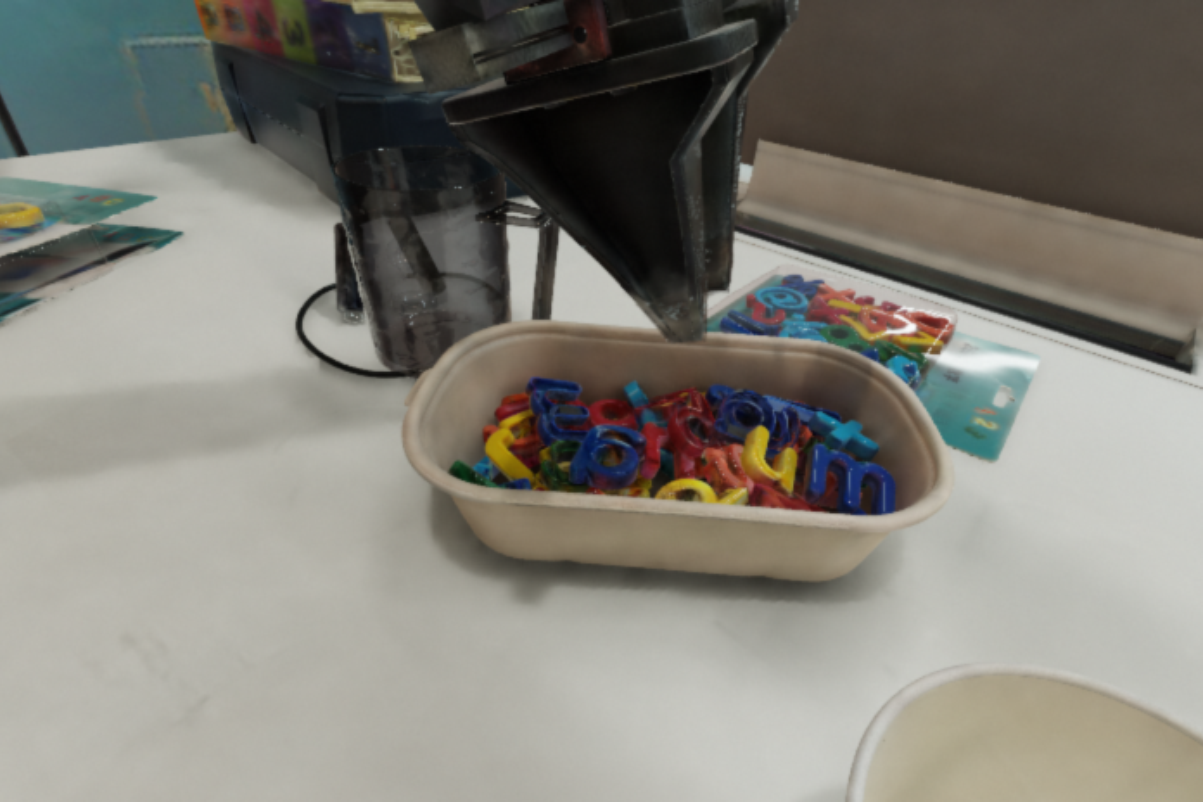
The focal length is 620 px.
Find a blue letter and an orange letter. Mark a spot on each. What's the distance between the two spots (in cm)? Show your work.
Blue letter: at (624, 448), depth ≈ 22.6 cm
Orange letter: at (721, 479), depth ≈ 21.9 cm
Offset in the image plane ≈ 3.6 cm
Depth offset = 22.6 − 21.9 = 0.7 cm
Total distance = √(offset in the image plane² + depth offset²) = √(3.6² + 0.7²) = 3.7 cm
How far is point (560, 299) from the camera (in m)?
0.399
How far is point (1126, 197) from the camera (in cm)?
45.6
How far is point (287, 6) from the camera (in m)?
0.519
